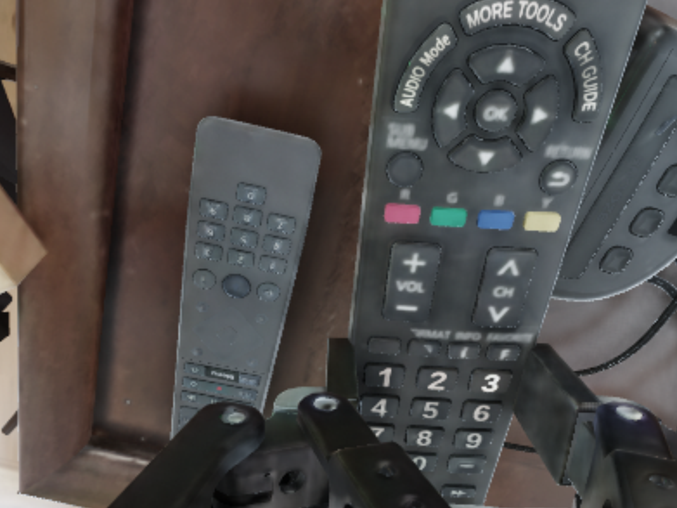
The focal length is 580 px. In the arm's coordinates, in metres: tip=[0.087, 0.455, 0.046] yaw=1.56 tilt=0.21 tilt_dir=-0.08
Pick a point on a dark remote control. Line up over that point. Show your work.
Dark remote control: pixel (246, 269)
Where the gripper would land: (424, 335)
Offset right in the image ~ -0.065 m
Offset up in the image ~ -0.011 m (measured parallel to the ground, though from here the point appears above the landing spot)
Image right, in the arm's axes = (cos(yaw), sin(yaw)) = (cos(1.56), sin(1.56)) = (0.011, 1.000)
Image up, in the arm's axes = (-sin(yaw), cos(yaw)) = (-1.000, 0.011)
Move = offset right * image right + offset up * image up = -0.065 * (0.011, 1.000) + (-0.011) * (-1.000, 0.011) = (0.010, -0.065) m
New position = tip + move = (0.087, 0.455) + (0.010, -0.065) = (0.097, 0.390) m
Length of the move = sqrt(0.010**2 + (-0.065)**2) = 0.066 m
Lined up already (within 0.02 m)? 0.066 >= 0.02, so no
